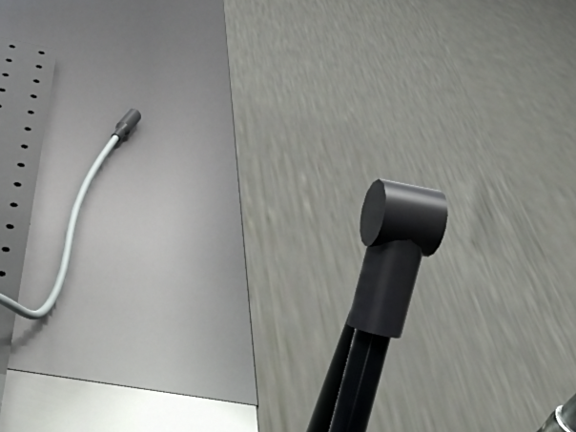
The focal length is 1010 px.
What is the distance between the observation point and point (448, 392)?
6.252ft

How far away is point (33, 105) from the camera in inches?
32.42

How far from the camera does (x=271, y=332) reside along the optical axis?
74.55 inches

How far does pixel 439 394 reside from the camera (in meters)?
1.893

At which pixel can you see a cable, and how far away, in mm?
(18, 309), 591 mm

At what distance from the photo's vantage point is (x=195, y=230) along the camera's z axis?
77.2 centimetres

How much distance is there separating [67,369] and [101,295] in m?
0.077

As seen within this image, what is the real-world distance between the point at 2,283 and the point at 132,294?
90 millimetres

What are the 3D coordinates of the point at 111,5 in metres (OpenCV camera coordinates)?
(-0.180, -0.214, 1.038)

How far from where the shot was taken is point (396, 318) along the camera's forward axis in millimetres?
426

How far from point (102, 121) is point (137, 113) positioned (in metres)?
0.031

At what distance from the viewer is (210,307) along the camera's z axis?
0.704m

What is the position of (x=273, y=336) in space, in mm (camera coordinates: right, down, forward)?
(-28, 226, 1886)

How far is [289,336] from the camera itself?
6.234 ft
